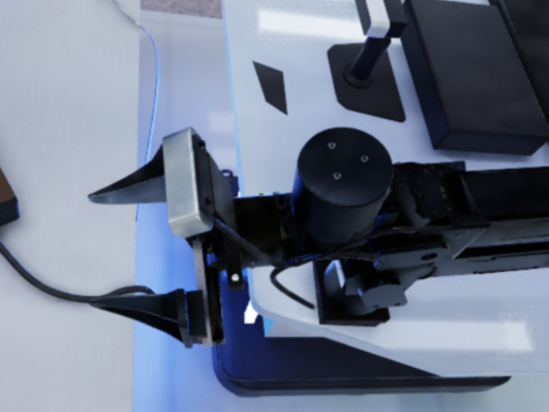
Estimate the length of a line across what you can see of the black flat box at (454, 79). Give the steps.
Real size ≈ 14.9 cm
Endpoints: (416, 91), (520, 60)
Size in pixels = √((520 − 416)² + (91 − 60)²) = 109 px
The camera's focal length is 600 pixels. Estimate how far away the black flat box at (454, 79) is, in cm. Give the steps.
Distance from the camera = focal length × real size / size in pixels = 600 × 14.9 / 109 = 82.0 cm
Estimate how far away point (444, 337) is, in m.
0.619
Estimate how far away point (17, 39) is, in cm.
71.0
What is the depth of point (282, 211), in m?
0.450
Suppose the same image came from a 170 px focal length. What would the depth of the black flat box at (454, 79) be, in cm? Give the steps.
Distance from the camera = focal length × real size / size in pixels = 170 × 14.9 / 109 = 23.2 cm
